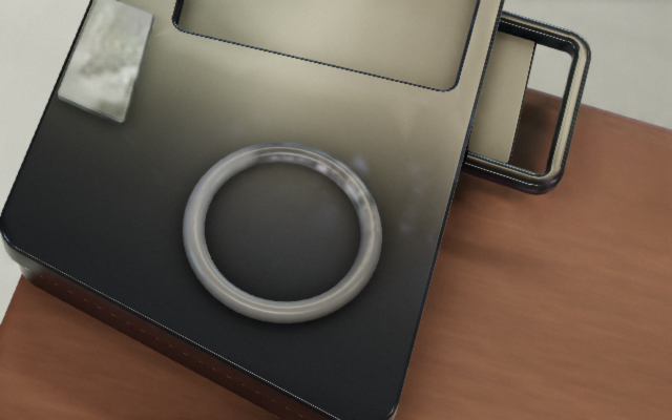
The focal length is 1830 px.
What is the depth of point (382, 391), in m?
0.727
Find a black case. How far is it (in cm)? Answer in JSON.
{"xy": [313, 217], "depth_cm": 75.9}
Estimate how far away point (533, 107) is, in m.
0.844
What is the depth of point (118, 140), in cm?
76.9
